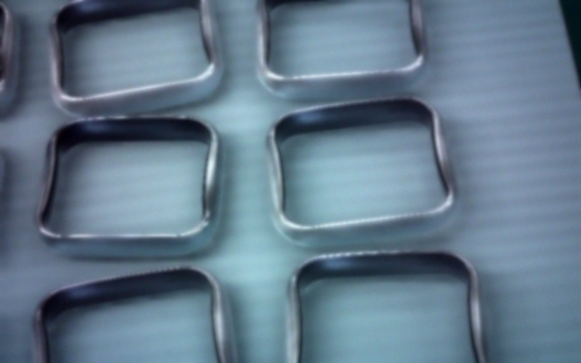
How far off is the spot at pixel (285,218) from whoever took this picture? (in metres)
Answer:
0.297
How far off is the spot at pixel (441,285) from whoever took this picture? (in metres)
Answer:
0.297
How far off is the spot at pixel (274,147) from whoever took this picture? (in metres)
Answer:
0.310
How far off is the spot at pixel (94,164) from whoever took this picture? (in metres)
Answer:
0.323
